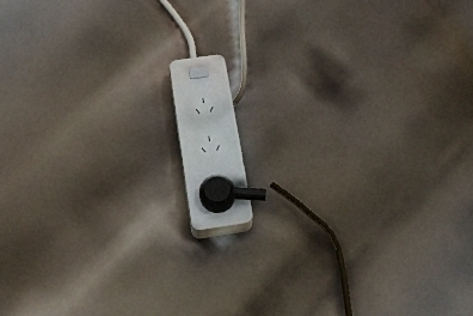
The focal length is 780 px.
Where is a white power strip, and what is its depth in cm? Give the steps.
Location: (204, 114)
Edge pixels: (180, 150), (239, 142)
Size in the image = sqrt((239 - 180)**2 + (150 - 142)**2) = 60 px
True size ~ 5.9 cm
Distance = focal length * true size / size in the image = 780 * 5.9 / 60 = 76.7 cm
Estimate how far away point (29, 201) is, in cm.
76.0
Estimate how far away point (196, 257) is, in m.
0.738
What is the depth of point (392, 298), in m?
0.724
